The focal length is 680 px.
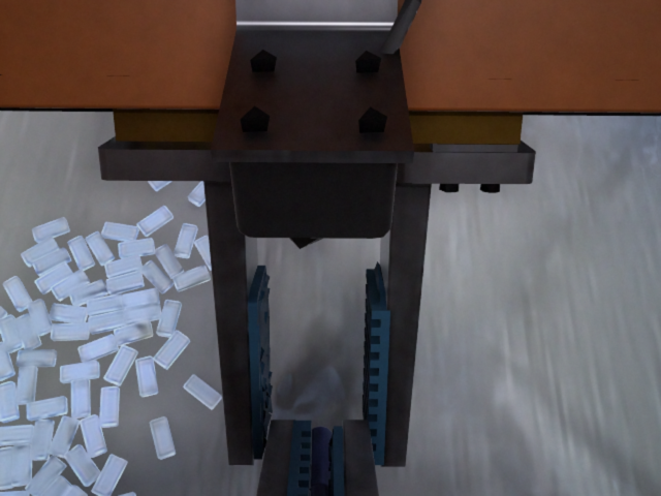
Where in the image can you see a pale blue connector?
(150, 268)

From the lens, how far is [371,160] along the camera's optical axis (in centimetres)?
9.1

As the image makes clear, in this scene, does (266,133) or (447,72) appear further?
(447,72)

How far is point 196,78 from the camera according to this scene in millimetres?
119

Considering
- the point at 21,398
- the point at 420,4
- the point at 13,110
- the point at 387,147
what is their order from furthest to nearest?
the point at 21,398
the point at 13,110
the point at 420,4
the point at 387,147

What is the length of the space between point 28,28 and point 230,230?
0.170ft

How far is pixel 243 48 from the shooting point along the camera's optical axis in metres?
0.110

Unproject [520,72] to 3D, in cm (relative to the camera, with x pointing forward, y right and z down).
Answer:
(11.9, 3.3, -3.1)

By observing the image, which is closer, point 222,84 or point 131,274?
point 222,84

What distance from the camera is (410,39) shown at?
0.117 m

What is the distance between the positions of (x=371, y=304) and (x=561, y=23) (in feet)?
0.222

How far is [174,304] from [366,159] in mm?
162

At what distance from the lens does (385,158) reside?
91mm

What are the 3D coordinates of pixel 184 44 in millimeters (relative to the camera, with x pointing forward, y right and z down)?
(118, -25, -35)

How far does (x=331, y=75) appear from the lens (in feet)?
0.341

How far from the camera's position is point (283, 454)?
140mm

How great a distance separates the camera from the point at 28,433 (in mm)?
220
